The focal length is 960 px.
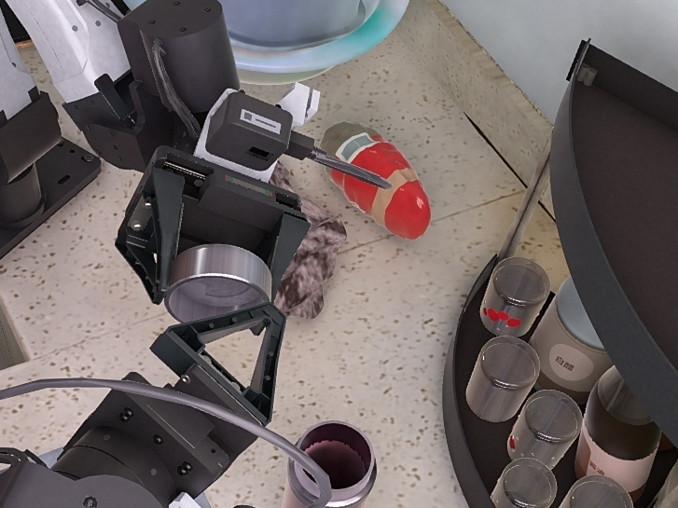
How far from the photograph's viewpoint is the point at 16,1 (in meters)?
0.689

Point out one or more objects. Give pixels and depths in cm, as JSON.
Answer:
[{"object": "clear drinking glass", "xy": [548, 429], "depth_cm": 79.6}, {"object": "small glass", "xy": [585, 504], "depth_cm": 76.2}]

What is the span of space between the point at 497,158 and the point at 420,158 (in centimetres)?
9.2

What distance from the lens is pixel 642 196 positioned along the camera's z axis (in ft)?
2.257

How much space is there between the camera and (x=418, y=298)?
966mm

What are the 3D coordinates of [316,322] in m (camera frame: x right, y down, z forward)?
(-0.022, 0.067, 0.933)

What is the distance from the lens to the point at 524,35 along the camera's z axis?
3.359 ft

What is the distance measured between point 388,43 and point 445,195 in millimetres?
255

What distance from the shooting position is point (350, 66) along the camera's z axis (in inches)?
46.14

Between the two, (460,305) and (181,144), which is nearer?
(181,144)

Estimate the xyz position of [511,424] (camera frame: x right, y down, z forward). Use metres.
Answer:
(0.159, 0.157, 0.873)

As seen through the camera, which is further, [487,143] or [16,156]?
[487,143]

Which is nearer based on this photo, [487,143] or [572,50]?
[572,50]

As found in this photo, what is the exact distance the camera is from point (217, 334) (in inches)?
19.20

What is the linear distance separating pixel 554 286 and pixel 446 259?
0.117m

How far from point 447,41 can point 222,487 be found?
590 millimetres

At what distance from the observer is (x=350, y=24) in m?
1.097

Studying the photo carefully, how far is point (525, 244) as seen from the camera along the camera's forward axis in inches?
40.47
